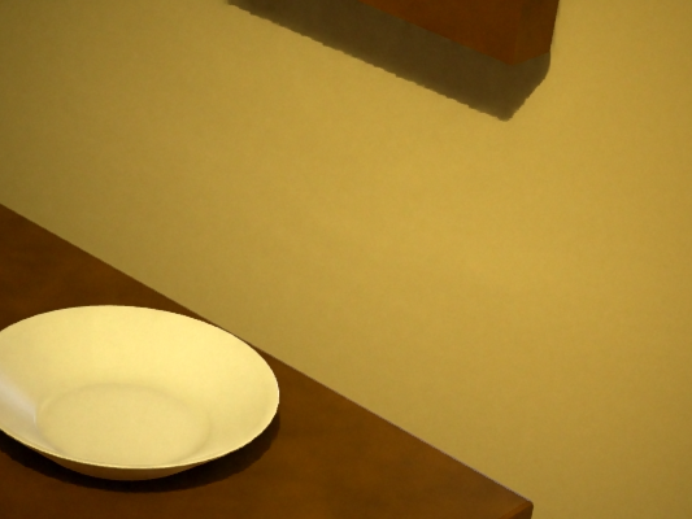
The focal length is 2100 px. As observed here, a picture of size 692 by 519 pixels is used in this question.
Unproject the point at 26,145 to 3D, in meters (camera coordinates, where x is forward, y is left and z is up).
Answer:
(1.528, 0.232, 0.082)

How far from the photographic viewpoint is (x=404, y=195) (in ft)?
4.23

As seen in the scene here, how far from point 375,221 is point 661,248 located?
21.3 cm

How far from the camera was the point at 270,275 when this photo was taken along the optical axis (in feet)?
4.56

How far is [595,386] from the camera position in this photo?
1228mm

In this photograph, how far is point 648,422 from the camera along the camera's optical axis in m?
1.21

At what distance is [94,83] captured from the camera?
1.46m

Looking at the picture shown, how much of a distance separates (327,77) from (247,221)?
0.440ft

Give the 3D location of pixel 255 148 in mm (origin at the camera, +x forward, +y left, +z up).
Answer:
(1366, 59, 72)

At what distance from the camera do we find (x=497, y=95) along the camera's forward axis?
3.992 ft

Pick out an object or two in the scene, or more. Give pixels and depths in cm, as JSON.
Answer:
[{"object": "dish", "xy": [166, 423], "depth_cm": 122.4}]

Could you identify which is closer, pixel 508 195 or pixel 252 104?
pixel 508 195

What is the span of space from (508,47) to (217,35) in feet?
0.95

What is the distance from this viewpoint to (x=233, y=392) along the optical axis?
1236 mm

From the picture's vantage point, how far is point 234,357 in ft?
4.11

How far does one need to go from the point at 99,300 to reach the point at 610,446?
0.35 m

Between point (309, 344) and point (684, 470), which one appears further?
point (309, 344)

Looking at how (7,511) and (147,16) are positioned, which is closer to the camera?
(7,511)
